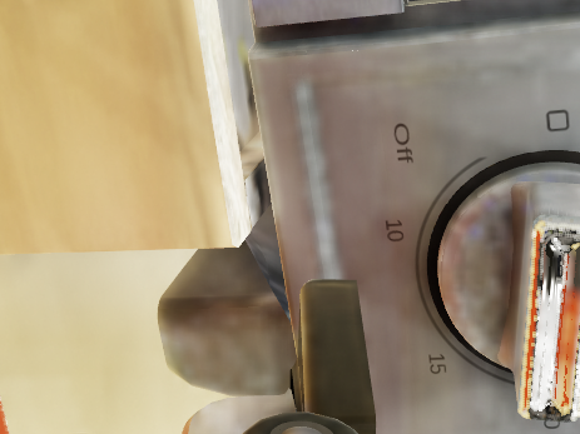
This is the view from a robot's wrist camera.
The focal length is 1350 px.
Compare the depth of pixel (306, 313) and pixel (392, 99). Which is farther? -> Pixel (392, 99).
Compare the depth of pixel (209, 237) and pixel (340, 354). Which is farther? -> Pixel (209, 237).
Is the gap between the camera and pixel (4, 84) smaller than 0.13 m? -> No.
